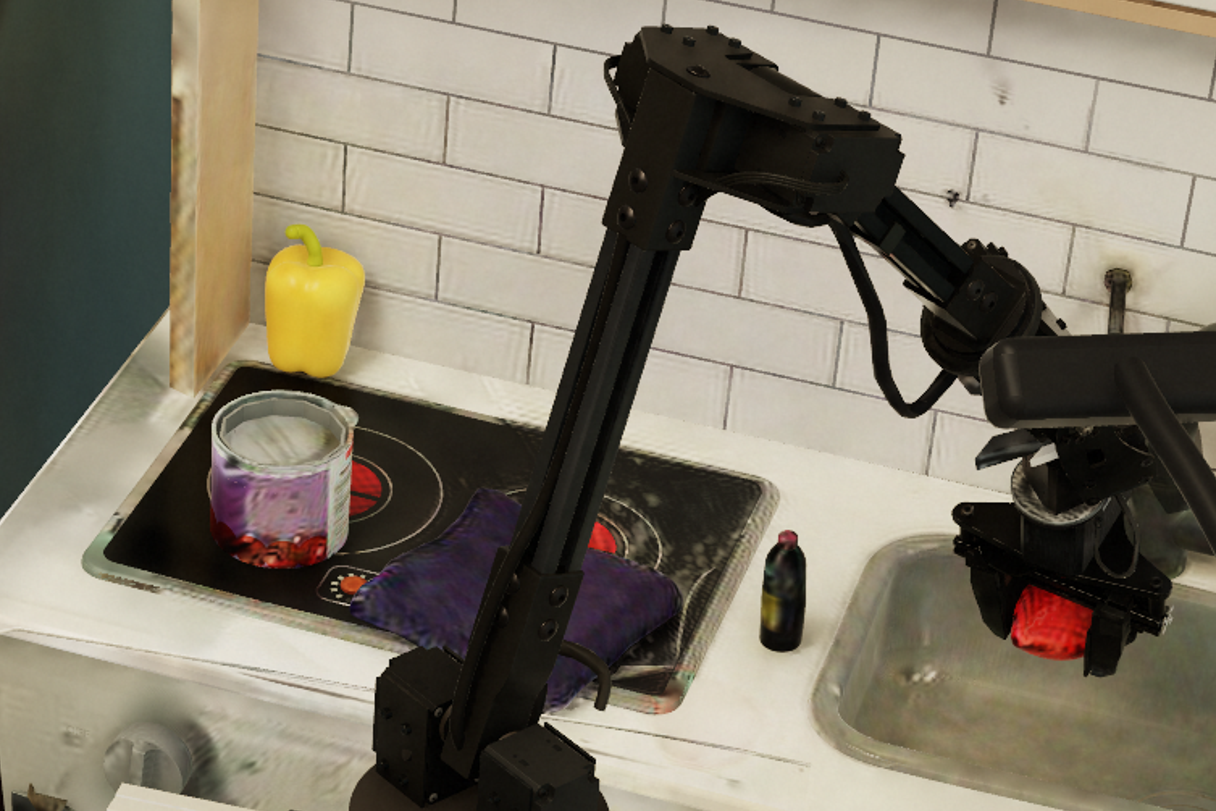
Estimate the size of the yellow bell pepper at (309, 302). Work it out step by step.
Actual span: about 6.2 cm
Endpoints: (293, 371), (323, 247)
Span in pixels = sqrt((323 - 293)^2 + (371 - 247)^2) = 128 px
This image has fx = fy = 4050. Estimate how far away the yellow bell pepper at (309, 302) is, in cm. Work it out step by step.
Distance from the camera = focal length * actual span / span in pixels = 4050 * 6.2 / 128 = 196.2 cm
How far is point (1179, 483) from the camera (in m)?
1.28
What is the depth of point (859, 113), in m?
1.41
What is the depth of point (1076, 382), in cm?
132.0
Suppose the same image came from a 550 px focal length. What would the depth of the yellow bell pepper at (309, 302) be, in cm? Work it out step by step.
Distance from the camera = focal length * actual span / span in pixels = 550 * 6.2 / 128 = 26.6 cm
